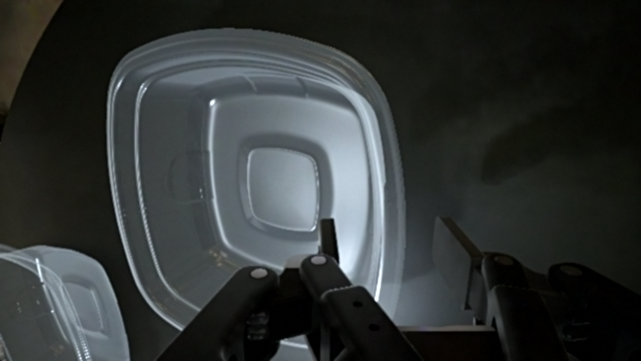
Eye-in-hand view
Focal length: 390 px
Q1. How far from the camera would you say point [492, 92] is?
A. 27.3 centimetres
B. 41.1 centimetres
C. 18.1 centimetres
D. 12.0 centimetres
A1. C

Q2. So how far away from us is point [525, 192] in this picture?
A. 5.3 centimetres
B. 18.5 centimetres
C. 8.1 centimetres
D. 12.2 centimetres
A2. B

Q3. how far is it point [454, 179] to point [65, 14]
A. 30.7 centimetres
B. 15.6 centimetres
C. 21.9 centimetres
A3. A

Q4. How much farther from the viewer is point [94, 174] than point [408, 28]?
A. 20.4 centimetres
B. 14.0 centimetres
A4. B

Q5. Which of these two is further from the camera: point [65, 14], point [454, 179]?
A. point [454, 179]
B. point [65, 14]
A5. B

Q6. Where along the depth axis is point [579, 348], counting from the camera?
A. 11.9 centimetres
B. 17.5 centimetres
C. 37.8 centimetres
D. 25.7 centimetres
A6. A

